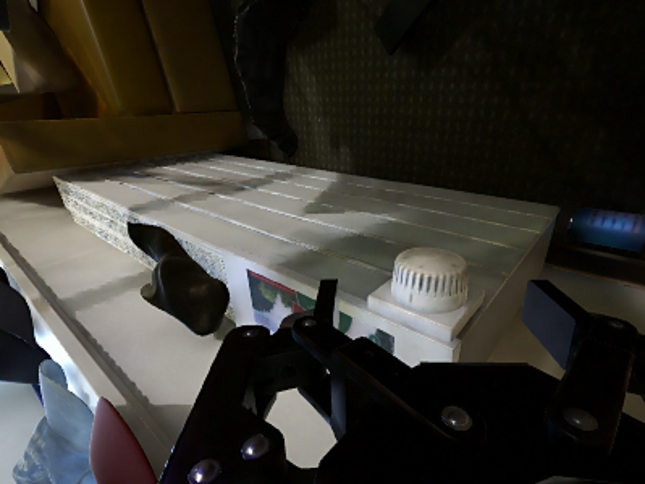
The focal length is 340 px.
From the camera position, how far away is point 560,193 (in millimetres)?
669

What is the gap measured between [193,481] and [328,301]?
0.08 metres

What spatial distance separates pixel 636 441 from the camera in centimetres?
6.3

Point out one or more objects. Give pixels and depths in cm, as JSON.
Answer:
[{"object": "blue can", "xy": [621, 237], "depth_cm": 56.6}, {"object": "white knob", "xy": [445, 272], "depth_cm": 25.4}]

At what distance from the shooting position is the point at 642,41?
0.53m

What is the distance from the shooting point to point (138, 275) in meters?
0.66

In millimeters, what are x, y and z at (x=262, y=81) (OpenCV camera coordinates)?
(-177, -495, 1114)

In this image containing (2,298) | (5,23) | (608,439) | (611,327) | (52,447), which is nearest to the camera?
(608,439)

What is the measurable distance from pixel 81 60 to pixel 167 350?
2.983 ft

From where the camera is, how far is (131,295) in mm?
593

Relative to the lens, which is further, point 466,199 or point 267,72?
point 267,72

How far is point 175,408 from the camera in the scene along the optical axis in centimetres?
36.4

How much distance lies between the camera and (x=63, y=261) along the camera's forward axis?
73.7cm

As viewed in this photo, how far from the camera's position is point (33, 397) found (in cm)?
86.3

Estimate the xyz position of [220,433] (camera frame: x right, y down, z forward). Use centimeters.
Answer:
(-2.1, 4.1, 7.2)

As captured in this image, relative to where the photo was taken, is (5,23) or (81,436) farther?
(81,436)

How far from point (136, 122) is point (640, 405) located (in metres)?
1.13

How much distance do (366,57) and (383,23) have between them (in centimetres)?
14.1
